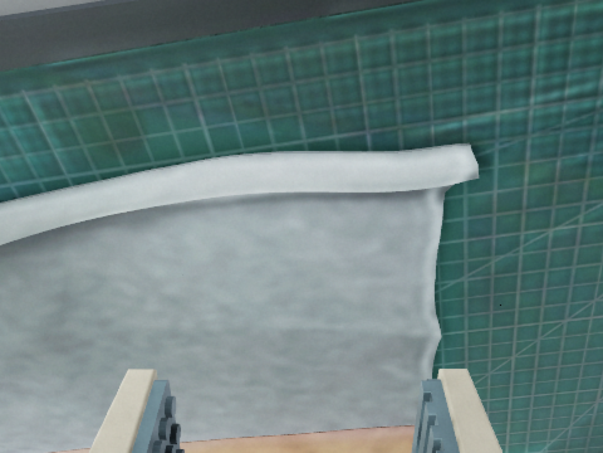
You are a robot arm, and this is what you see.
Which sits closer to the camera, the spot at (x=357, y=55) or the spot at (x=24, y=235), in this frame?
the spot at (x=357, y=55)

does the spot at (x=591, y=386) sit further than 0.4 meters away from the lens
no

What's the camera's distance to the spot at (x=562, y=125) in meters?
0.183 meters

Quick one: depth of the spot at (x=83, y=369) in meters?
0.254 meters

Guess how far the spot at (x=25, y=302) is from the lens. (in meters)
0.226 meters

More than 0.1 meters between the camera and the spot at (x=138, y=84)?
yes

